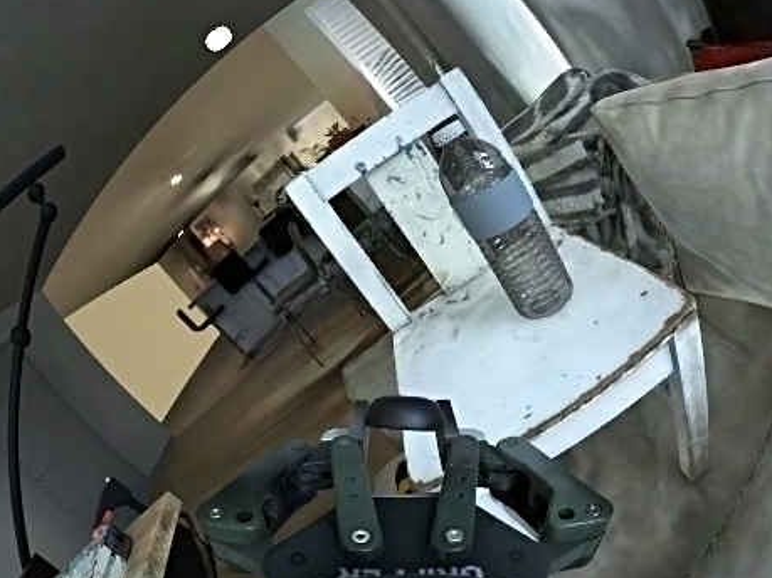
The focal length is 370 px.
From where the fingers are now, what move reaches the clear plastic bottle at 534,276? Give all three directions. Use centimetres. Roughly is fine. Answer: right 12, up 6, forward 13
